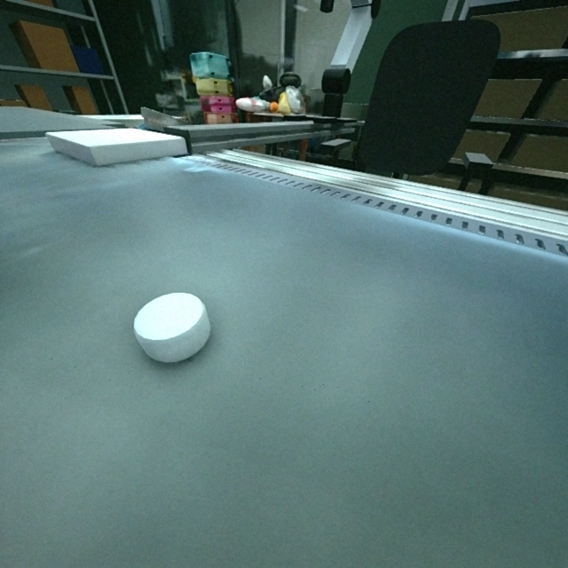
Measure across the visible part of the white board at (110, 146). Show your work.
True size ≈ 18.0 cm
Edges: (55, 149), (185, 143)
Apparent size = √((185 - 55)² + (149 - 143)²) = 130 px
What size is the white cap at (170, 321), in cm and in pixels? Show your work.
True size ≈ 2.3 cm
Edges: (158, 297), (188, 357)
Apparent size = √((188 - 158)² + (357 - 297)²) = 67 px
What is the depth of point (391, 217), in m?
0.174
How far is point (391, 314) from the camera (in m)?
0.093
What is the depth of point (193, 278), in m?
0.107
